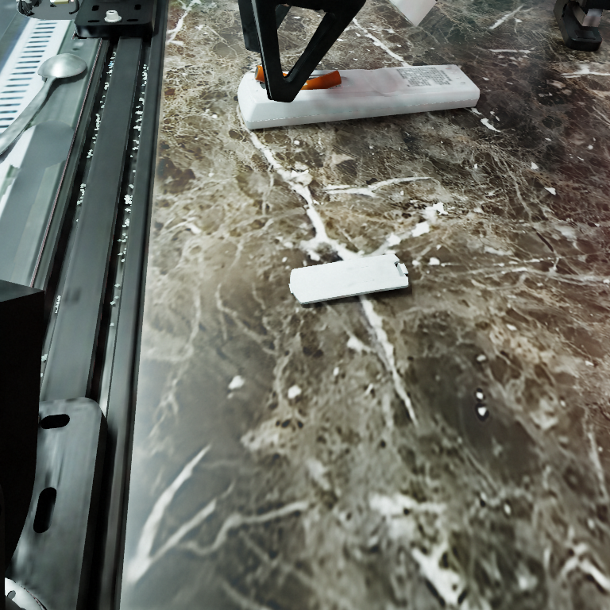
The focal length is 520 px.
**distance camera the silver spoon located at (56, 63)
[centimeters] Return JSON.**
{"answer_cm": 41.5}

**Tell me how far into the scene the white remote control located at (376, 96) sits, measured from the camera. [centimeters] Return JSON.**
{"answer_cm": 38.3}

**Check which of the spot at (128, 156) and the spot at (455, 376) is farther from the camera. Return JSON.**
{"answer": "spot at (128, 156)"}

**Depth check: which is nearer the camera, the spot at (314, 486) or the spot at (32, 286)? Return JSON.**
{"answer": "spot at (314, 486)"}

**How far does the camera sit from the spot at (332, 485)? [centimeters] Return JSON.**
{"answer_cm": 20.2}

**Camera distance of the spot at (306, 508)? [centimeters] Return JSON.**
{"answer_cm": 19.6}

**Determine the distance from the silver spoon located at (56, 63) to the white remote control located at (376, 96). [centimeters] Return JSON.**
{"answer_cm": 25.5}

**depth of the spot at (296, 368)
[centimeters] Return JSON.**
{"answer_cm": 23.9}

